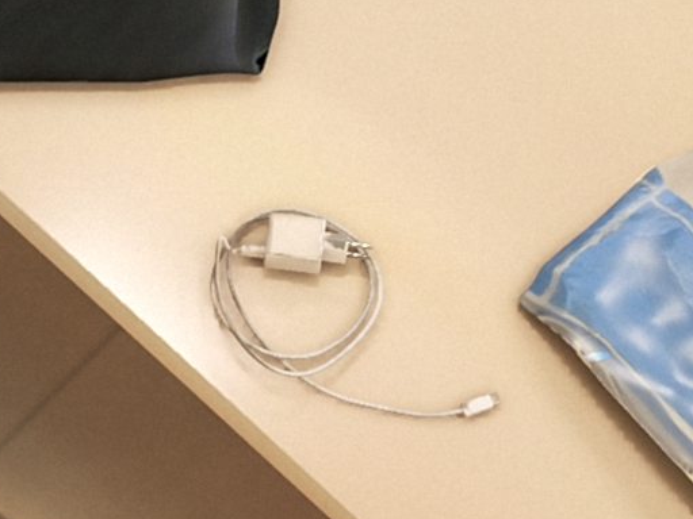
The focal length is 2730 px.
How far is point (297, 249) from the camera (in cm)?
190.6
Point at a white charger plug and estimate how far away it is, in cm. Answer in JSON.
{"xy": [293, 245], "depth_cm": 190.7}
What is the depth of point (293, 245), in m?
1.907
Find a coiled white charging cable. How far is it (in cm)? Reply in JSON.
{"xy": [247, 250], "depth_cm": 191.4}
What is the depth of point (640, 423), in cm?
188.5
